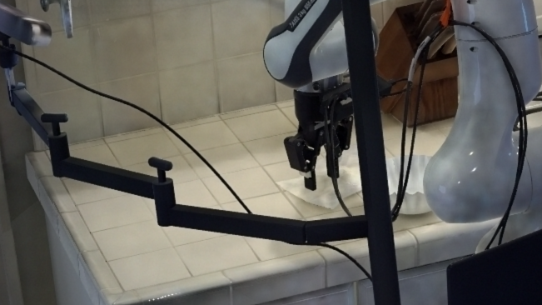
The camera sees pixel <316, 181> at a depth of 3.22 m.
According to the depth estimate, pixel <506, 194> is 2.53 m from the camera.
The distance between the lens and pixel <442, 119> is 3.42 m.
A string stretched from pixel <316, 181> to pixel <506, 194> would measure 0.73 m.
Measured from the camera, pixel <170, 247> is 3.05 m away.
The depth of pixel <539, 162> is 2.54 m.
